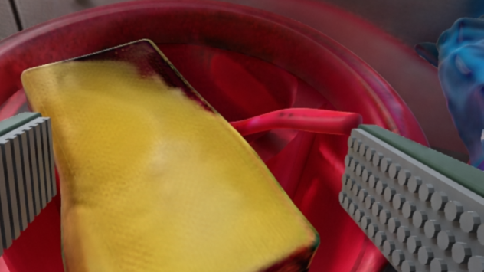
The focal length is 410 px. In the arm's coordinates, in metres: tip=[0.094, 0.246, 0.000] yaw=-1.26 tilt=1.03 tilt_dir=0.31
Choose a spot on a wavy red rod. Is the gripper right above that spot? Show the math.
Wavy red rod: at (265, 121)
Going straight down, the gripper lands at: (197, 163)
Offset right in the picture ≈ 0.025 m
Offset up in the picture ≈ 0.028 m
Picture right, in the arm's axes = (cos(yaw), sin(yaw)) = (cos(-1.26), sin(-1.26)) = (0.306, -0.952)
Picture up, in the arm's axes = (-sin(yaw), cos(yaw)) = (0.952, 0.306)
Move = offset right × picture right + offset up × picture up = 0.025 × (0.306, -0.952) + 0.028 × (0.952, 0.306) = (0.034, -0.015) m
Target = tip + move = (0.094, 0.246) + (0.034, -0.015) = (0.128, 0.231) m
Length of the move = √(0.034² + (-0.015)²) = 0.037 m
Lined up (within 0.02 m)? 0.037 ≥ 0.02, so no
